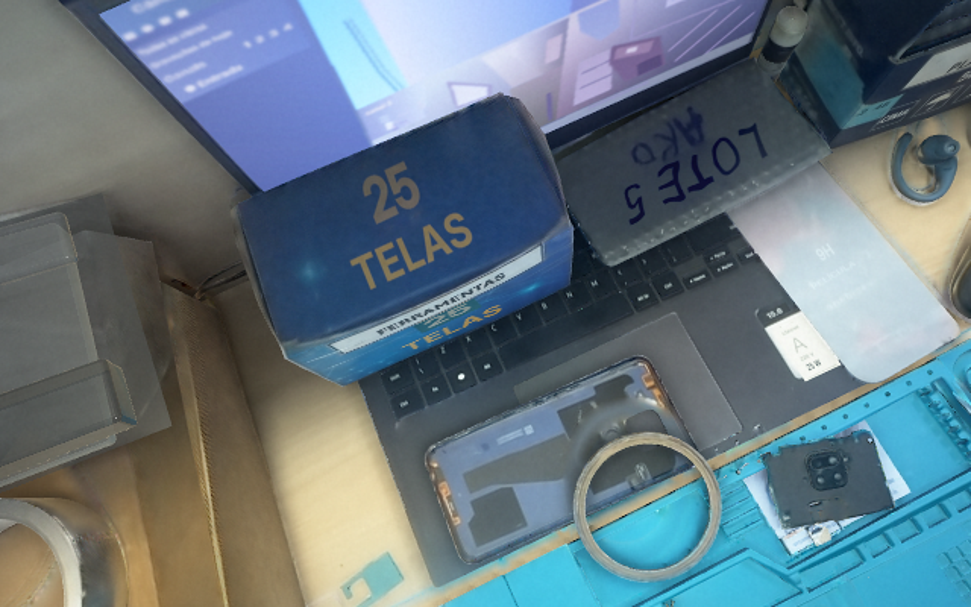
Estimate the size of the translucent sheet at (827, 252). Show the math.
Real size ~ 14.2 cm
Edge pixels: (774, 186), (914, 361)
Apparent size = sqrt((914 - 774)**2 + (361 - 186)**2) = 224 px
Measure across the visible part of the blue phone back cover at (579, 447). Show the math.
Real size ~ 16.2 cm
Edge pixels: (441, 510), (674, 405)
Apparent size = sqrt((674 - 441)**2 + (510 - 405)**2) = 256 px
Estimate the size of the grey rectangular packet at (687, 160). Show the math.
Real size ~ 17.6 cm
Edge pixels: (575, 219), (793, 106)
Apparent size = sqrt((793 - 575)**2 + (219 - 106)**2) = 246 px
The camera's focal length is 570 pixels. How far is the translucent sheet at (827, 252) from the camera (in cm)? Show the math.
Depth = focal length * real size / apparent size = 570 * 14.2 / 224 = 36.1 cm
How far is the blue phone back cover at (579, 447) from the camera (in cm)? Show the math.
Depth = focal length * real size / apparent size = 570 * 16.2 / 256 = 36.1 cm
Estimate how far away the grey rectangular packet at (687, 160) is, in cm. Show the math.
Depth = focal length * real size / apparent size = 570 * 17.6 / 246 = 40.8 cm
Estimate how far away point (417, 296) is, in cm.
30.7
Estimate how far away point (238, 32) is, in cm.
24.8
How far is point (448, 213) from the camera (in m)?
0.32
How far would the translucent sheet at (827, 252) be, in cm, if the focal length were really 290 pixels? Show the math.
Depth = focal length * real size / apparent size = 290 * 14.2 / 224 = 18.4 cm
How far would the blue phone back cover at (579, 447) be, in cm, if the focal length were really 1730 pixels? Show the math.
Depth = focal length * real size / apparent size = 1730 * 16.2 / 256 = 109.5 cm
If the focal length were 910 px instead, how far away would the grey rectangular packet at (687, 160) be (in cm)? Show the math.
Depth = focal length * real size / apparent size = 910 * 17.6 / 246 = 65.1 cm
